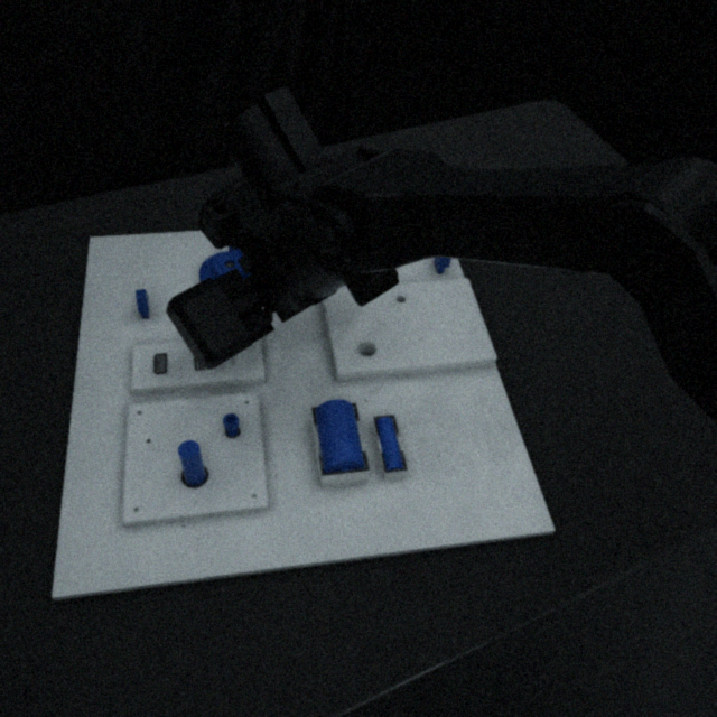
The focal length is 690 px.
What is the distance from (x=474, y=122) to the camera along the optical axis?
92.0 centimetres

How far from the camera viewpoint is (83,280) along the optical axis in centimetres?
69.9

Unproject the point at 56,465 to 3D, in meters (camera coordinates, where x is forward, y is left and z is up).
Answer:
(0.570, 0.248, -0.088)

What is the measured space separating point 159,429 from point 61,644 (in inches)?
6.88

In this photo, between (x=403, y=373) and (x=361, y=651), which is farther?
(x=403, y=373)

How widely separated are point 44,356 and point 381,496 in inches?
13.22

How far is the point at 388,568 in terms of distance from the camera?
534 mm

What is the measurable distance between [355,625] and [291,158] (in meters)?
0.331

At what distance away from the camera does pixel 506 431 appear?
61.2 centimetres

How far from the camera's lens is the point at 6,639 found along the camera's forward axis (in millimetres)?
484

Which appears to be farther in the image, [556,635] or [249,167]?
[556,635]

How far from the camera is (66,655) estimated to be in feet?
1.576

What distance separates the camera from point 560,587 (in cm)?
53.3

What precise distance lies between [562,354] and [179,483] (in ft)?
1.245

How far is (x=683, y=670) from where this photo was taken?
122.4cm

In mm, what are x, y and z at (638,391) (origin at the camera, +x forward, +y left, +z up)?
(657, -265, -31)
